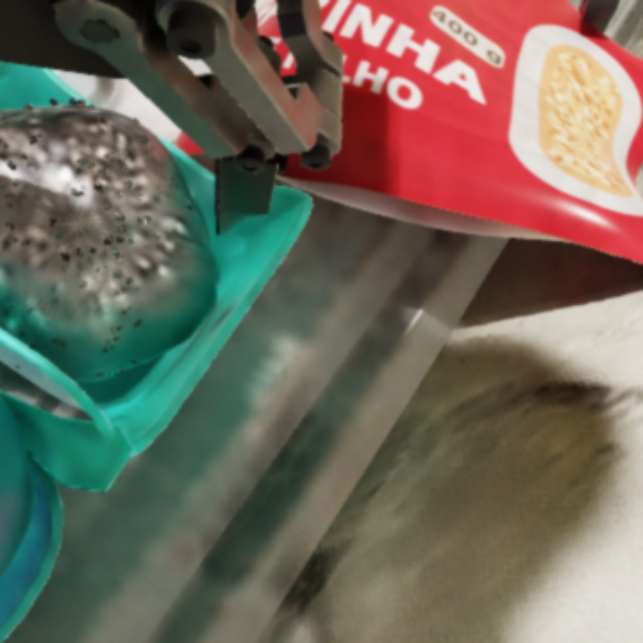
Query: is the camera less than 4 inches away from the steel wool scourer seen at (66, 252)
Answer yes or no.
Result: No.
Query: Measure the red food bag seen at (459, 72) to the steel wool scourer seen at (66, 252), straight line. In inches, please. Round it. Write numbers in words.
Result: Five inches.
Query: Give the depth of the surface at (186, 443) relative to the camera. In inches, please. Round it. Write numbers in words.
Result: Nine inches.
